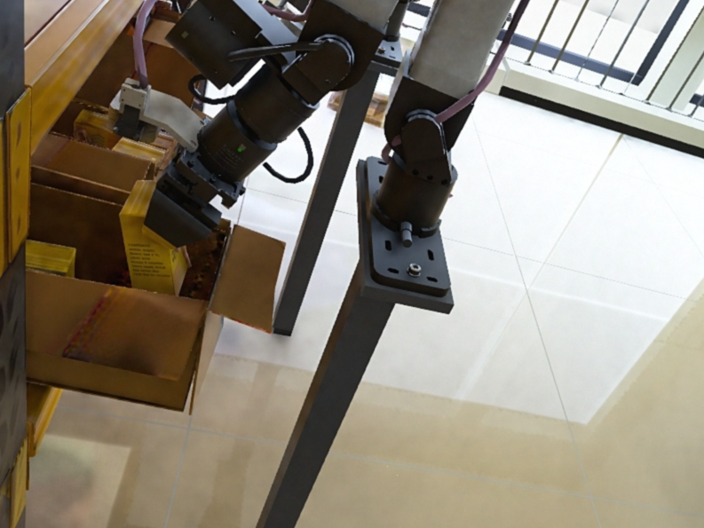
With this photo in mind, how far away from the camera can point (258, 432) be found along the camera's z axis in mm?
1196

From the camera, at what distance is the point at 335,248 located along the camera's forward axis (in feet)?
5.541

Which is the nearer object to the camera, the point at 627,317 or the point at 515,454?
the point at 515,454

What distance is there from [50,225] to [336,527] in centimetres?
66.5

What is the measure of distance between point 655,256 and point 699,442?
2.704 ft

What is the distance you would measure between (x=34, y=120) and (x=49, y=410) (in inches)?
14.70

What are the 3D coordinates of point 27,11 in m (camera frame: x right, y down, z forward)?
(-0.248, -0.194, 0.523)

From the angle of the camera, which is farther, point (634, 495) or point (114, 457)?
point (634, 495)

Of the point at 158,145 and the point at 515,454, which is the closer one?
the point at 158,145

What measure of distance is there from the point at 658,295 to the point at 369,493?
1258 mm

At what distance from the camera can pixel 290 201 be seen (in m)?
1.794

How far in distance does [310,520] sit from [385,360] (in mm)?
424

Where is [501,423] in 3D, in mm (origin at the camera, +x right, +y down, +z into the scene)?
(313, 336, 1384)

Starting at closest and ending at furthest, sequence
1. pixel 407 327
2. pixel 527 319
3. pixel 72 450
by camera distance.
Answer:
pixel 72 450
pixel 407 327
pixel 527 319

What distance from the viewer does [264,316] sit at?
2.150 feet

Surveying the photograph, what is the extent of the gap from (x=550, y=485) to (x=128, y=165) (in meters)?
0.991

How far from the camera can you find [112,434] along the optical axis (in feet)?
3.650

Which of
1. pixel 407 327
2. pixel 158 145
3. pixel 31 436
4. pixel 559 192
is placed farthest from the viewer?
pixel 559 192

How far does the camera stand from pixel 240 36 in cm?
53.5

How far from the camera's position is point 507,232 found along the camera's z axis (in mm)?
2010

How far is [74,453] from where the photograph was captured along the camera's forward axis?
1.068 m

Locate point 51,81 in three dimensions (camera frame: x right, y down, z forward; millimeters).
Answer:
(-216, -132, 492)

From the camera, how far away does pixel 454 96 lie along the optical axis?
0.526 m
